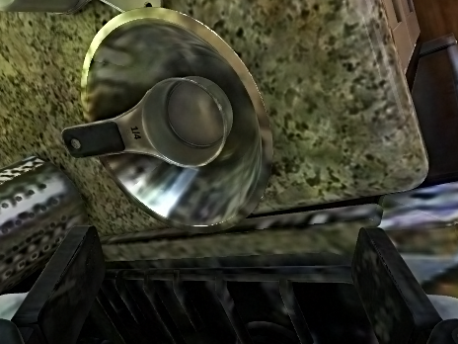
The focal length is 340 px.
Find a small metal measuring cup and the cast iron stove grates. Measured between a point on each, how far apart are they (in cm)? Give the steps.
Small metal measuring cup: at (180, 122), depth ≈ 24.5 cm
Cast iron stove grates: at (336, 275), depth ≈ 22.3 cm
Difference across the image ≈ 15.0 cm
Depth difference = 24.5 − 22.3 = 2.2 cm
Distance = √(difference across the image² + depth difference²) = √(15.0² + 2.2²) = 15.2 cm
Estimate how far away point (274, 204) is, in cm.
25.5
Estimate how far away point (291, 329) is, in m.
0.297
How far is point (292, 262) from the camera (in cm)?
26.1
